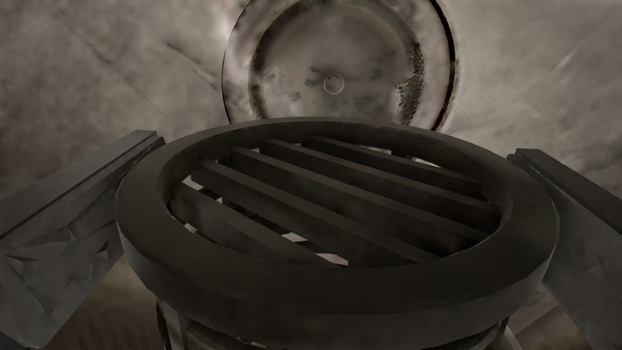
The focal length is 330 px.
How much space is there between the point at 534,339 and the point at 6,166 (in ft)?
1.319

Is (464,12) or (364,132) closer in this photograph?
(364,132)

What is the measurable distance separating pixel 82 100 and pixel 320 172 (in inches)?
5.69

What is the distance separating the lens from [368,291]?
0.101 ft

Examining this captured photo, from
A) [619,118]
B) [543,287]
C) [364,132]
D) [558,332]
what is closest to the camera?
[364,132]

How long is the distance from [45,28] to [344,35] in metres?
0.136

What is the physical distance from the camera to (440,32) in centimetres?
15.4

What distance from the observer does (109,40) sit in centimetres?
14.6

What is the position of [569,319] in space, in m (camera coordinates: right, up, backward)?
(0.215, -0.120, -0.275)

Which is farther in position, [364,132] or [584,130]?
[584,130]

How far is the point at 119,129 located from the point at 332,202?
0.150m

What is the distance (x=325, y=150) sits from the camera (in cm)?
8.5

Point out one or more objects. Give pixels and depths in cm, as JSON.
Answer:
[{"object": "dark grey cage filter", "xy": [428, 279], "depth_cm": 3.2}]

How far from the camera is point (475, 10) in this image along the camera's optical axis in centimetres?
15.0

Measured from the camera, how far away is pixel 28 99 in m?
0.157

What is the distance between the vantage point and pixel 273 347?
0.106 metres

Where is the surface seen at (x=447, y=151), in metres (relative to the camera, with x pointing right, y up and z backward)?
(0.030, 0.005, -0.072)

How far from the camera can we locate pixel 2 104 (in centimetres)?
15.7
